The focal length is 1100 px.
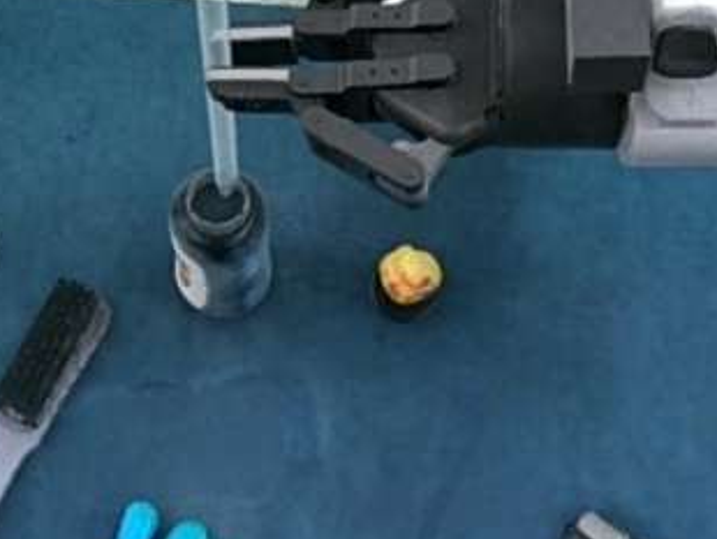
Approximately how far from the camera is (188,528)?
25.61 inches

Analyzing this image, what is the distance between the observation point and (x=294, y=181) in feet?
2.500

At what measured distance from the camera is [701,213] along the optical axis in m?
0.778

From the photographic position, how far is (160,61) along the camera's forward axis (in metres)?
0.787

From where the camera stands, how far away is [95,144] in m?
0.760

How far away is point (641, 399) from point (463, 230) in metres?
0.154

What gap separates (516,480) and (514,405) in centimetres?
4.6

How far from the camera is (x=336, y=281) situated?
0.739 m

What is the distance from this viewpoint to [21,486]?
0.675 meters

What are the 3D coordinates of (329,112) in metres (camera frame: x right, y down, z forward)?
(-0.012, -0.066, 0.456)

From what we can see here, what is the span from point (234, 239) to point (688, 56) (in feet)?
0.973

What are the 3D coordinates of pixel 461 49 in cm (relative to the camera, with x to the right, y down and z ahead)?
(4.3, -9.3, 46.1)

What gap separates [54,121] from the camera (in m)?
0.763

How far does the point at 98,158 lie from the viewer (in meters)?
0.756

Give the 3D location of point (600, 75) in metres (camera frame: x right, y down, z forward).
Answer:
(0.084, -0.068, 0.390)
